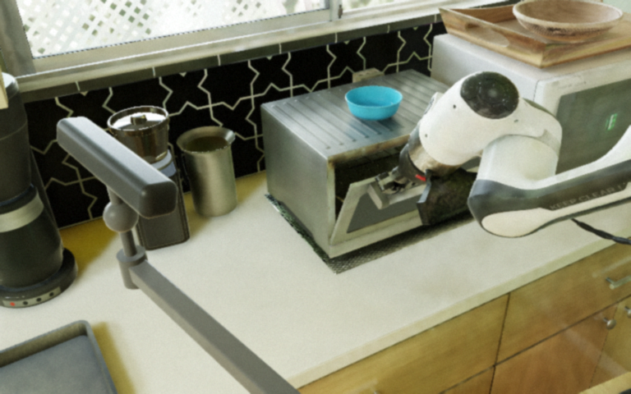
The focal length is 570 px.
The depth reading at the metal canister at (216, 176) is 4.2 ft.
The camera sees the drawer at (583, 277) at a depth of 4.1 ft.
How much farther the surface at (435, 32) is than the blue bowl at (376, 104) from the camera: 1.2 ft.
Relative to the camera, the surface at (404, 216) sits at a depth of 3.9 ft.
